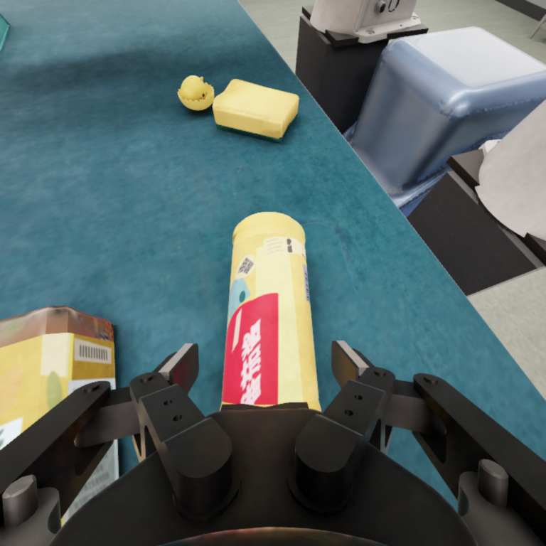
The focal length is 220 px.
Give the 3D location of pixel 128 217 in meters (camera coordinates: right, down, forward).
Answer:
(-0.153, -0.059, 0.227)

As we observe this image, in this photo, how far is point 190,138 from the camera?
11.13 inches

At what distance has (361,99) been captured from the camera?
525 millimetres

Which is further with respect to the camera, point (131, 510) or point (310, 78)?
point (310, 78)

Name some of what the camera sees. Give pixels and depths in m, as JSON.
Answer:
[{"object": "small round yellow toy", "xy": [193, 87], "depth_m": 0.280}, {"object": "yellow sponge", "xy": [266, 109], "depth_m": 0.268}, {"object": "large yellow bottle", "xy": [264, 360], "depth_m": 0.114}]

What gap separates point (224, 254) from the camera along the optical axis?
20.9 centimetres

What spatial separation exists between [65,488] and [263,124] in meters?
0.32

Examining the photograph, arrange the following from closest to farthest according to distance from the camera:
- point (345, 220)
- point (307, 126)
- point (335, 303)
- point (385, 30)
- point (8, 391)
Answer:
point (8, 391), point (335, 303), point (345, 220), point (307, 126), point (385, 30)

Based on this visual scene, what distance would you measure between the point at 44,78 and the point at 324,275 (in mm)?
529

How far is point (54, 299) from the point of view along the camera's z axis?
0.19m

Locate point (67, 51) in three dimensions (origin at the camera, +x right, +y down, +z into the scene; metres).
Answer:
(-0.359, -0.388, 0.376)

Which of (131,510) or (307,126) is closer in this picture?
(131,510)

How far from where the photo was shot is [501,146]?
243mm

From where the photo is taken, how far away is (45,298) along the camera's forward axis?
0.616ft

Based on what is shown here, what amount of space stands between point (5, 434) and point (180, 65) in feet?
1.65

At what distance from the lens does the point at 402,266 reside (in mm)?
207

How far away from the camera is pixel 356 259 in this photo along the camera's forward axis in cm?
21.0

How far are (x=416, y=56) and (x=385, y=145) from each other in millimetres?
121
